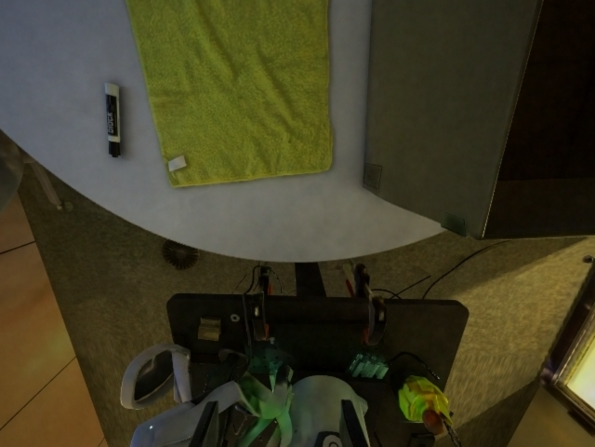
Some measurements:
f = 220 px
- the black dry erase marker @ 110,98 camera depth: 13in
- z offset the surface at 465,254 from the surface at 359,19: 38in
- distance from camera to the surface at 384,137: 13in
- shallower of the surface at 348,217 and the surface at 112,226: the surface at 348,217
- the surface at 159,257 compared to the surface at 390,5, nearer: the surface at 390,5
